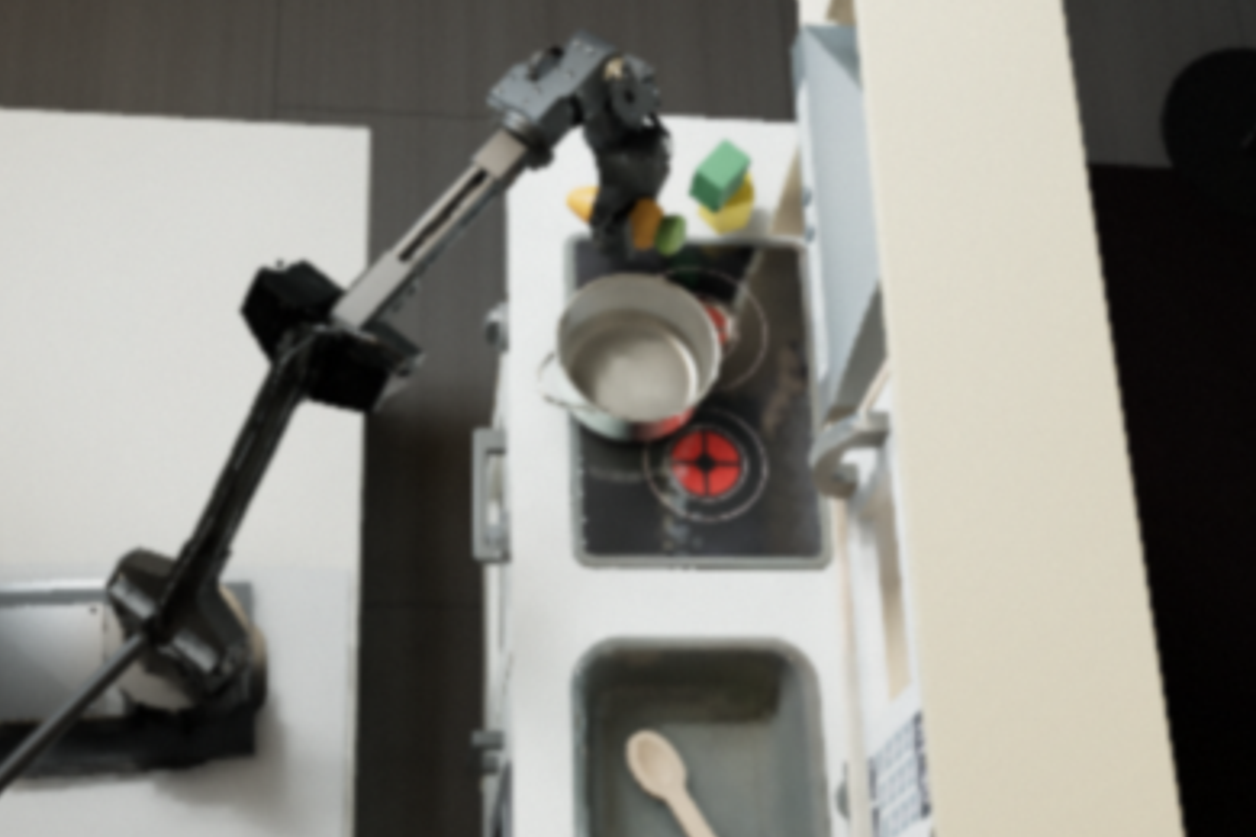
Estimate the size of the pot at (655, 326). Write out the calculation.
Actual size ≈ 12.8 cm
Edges: (557, 318), (705, 392)
Size in pixels = sqrt((705 - 557)^2 + (392 - 318)^2) = 165 px
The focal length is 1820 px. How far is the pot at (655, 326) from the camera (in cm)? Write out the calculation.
Depth = focal length * actual size / size in pixels = 1820 * 12.8 / 165 = 141.2 cm
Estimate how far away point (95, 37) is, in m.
2.07
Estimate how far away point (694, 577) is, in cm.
132.4
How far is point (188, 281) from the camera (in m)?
1.49
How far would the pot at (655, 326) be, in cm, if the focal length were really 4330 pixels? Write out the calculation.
Depth = focal length * actual size / size in pixels = 4330 * 12.8 / 165 = 335.9 cm
